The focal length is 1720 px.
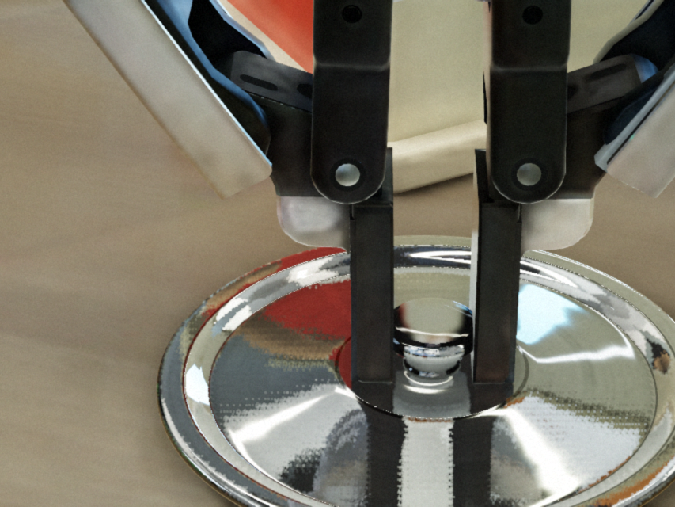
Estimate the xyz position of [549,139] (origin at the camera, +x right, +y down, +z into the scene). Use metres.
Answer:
(0.034, -0.018, 0.273)

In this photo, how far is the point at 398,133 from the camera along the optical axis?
37.3 centimetres

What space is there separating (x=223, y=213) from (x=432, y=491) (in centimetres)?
10.7

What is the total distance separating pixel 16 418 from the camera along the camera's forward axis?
309 mm

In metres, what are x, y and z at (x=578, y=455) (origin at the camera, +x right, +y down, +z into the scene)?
(0.041, 0.034, 0.290)

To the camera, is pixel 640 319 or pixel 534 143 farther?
pixel 640 319

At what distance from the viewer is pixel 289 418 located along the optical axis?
29.9 cm

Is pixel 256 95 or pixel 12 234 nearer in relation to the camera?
pixel 256 95

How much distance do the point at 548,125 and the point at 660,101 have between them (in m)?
0.018

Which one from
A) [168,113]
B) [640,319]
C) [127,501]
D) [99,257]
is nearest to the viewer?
[168,113]

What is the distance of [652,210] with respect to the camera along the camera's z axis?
366 mm

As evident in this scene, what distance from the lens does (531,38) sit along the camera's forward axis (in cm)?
26.0

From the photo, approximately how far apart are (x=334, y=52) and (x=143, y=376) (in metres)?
0.086

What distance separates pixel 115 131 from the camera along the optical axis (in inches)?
15.83

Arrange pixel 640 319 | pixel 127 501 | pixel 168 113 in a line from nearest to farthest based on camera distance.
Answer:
pixel 168 113 < pixel 127 501 < pixel 640 319

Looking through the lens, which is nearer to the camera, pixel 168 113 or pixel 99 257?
pixel 168 113

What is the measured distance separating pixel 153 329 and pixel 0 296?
34mm

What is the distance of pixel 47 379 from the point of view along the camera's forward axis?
0.319 metres

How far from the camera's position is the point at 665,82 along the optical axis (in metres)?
0.267

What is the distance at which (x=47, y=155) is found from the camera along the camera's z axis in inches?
15.46

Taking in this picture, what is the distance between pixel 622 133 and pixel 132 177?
14.4 cm

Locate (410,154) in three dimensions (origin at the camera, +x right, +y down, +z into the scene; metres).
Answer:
(0.016, -0.021, 0.369)
